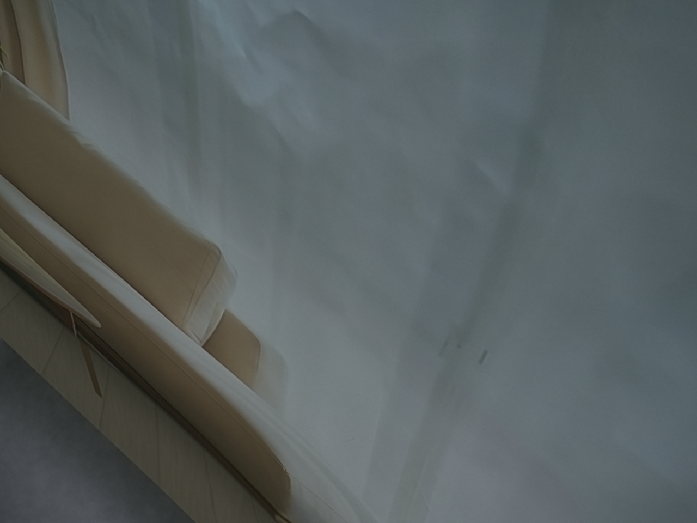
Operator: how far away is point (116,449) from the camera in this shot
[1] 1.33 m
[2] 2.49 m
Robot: 2
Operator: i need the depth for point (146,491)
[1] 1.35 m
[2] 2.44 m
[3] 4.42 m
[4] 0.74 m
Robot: 2
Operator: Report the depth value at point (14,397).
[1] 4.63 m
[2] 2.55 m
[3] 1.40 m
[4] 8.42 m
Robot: 2
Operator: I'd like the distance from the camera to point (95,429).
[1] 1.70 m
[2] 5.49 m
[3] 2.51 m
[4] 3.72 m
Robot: 3
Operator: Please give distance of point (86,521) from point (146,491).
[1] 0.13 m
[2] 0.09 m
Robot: 1
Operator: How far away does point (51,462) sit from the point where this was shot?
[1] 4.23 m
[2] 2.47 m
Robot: 2
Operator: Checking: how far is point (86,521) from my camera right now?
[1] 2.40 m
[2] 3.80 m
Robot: 1
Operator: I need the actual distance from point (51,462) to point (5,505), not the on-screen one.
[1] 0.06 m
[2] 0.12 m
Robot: 2
